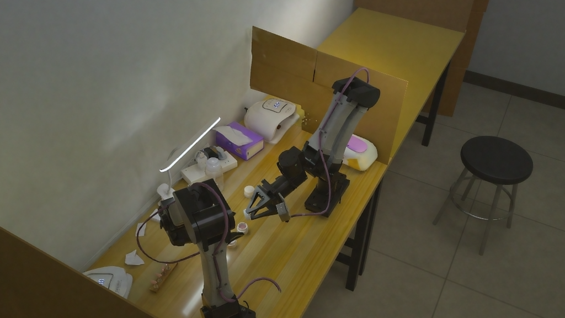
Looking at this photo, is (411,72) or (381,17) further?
(381,17)

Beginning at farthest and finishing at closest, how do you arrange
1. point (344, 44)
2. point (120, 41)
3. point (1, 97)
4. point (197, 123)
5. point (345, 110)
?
point (344, 44) > point (197, 123) > point (345, 110) > point (120, 41) > point (1, 97)

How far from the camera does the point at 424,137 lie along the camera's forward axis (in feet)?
10.627

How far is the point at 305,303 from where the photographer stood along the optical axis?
4.903ft

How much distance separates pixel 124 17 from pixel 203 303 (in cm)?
73.2

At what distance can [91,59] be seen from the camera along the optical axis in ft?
4.273

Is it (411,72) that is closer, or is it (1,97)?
(1,97)

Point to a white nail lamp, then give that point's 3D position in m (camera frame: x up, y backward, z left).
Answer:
(278, 113), at (0.169, -2.020, 0.015)

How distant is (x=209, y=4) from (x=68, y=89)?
1.974 feet

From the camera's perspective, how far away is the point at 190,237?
1.154m

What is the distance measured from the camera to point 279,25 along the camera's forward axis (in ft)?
7.297

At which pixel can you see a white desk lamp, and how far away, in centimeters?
(166, 194), 172.7 centimeters

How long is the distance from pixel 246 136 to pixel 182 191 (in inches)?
32.10

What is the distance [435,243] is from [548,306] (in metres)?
0.557

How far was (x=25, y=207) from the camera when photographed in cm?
126.0

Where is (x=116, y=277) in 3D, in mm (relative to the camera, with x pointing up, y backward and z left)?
(-309, -1422, 435)

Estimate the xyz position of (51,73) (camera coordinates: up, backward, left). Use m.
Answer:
(0.190, -1.203, 0.511)

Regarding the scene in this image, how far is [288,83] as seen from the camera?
203.7 cm

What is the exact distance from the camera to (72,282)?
964mm

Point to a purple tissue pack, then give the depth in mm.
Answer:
[242, 139], 1948 mm
